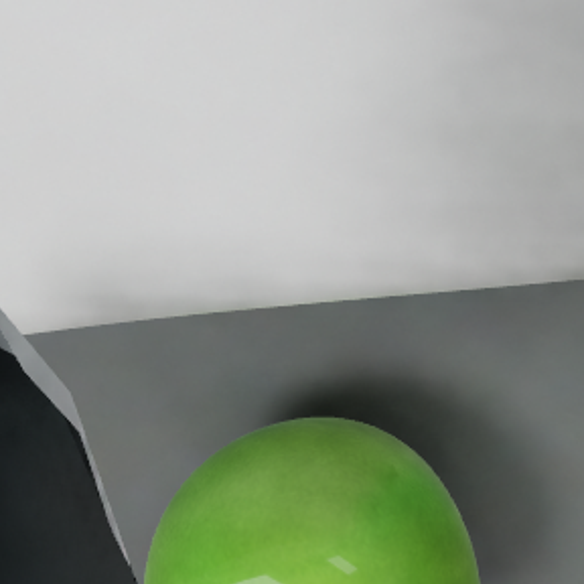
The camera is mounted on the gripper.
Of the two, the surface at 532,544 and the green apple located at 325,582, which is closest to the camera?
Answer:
green apple located at 325,582
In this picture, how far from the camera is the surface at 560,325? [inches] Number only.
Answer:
8.6
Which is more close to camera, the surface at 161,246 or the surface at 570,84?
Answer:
surface at 570,84
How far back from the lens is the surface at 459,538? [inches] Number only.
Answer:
8.0
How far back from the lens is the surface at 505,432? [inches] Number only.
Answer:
9.3
